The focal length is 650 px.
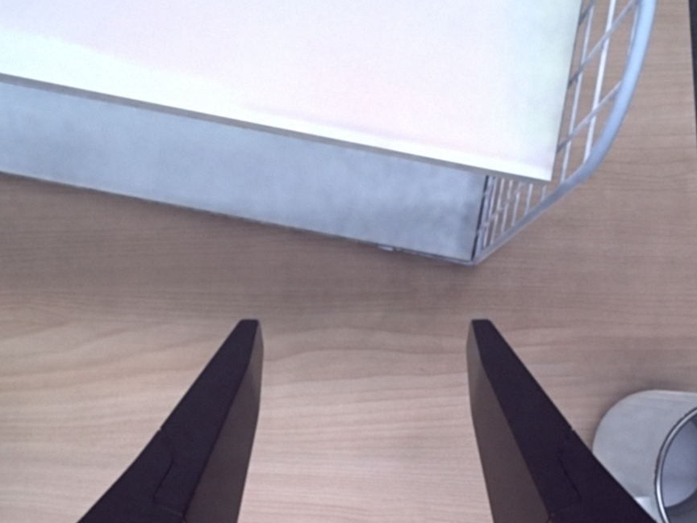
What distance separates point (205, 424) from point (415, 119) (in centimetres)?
14.2

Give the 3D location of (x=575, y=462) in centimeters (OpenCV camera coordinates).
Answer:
(3.7, 3.3, 10.5)

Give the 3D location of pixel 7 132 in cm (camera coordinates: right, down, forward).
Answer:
(-21.7, -8.2, 42.2)

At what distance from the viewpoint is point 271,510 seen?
400mm

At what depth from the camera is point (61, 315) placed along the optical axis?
42.1 centimetres

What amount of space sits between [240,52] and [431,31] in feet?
0.217

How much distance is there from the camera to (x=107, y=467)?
0.407 meters

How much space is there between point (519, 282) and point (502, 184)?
0.083m

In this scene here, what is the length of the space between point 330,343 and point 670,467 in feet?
0.731

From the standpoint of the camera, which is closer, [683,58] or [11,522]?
[11,522]

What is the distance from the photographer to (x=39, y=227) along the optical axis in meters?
0.430

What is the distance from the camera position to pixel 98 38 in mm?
229

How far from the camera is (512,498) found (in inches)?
4.51

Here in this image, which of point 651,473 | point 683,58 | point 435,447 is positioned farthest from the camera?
point 683,58

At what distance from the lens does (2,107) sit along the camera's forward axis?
1.393ft

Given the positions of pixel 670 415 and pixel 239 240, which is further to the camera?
pixel 239 240

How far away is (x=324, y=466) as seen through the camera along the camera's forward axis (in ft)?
1.322

